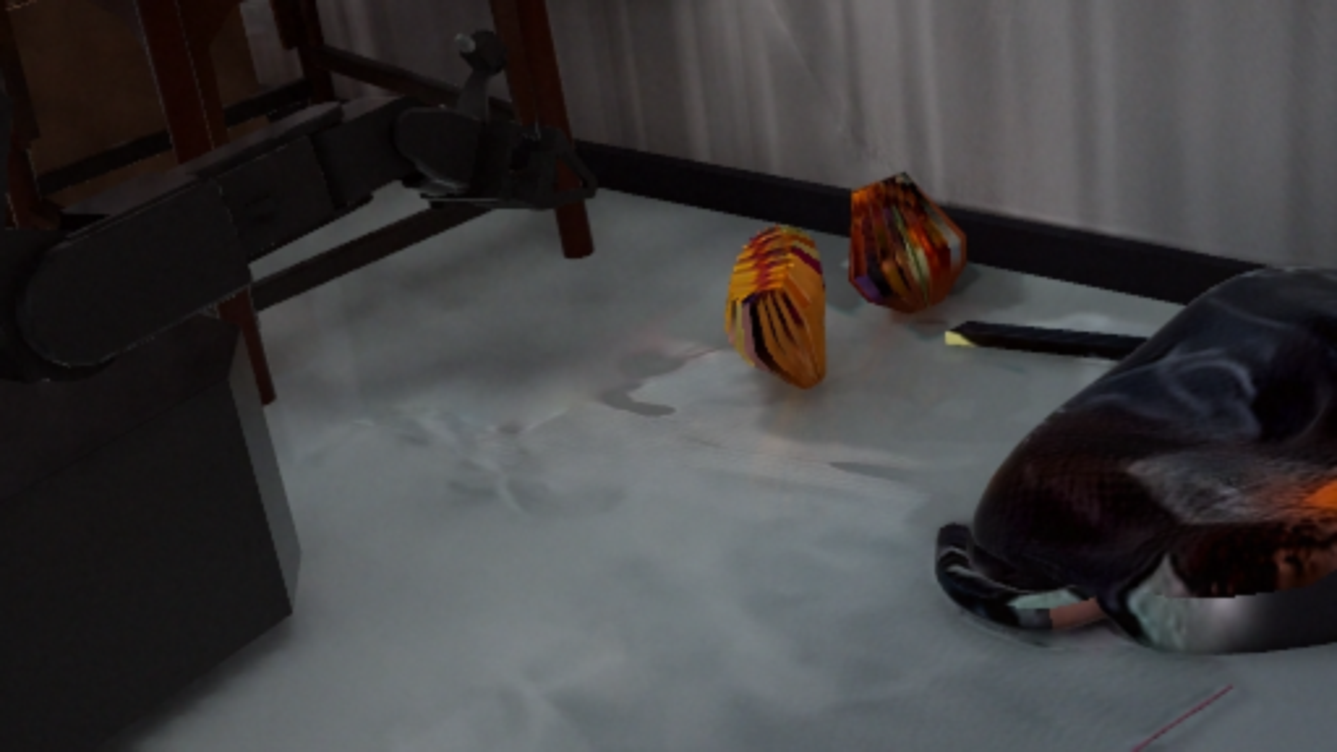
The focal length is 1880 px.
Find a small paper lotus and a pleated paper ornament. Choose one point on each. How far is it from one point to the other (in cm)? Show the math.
Small paper lotus: pixel (920, 275), depth ~ 177.4 cm
Pleated paper ornament: pixel (789, 272), depth ~ 165.2 cm
Offset across the image ~ 13.1 cm
Depth offset = 177.4 - 165.2 = 12.2 cm
Straight-line distance = sqrt(offset across the image**2 + depth offset**2) = sqrt(13.1**2 + 12.2**2) = 17.9 cm
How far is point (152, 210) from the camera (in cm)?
125.5
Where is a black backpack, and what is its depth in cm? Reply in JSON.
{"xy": [1241, 500], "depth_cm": 135.6}
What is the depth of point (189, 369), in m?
1.367
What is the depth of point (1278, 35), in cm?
161.1
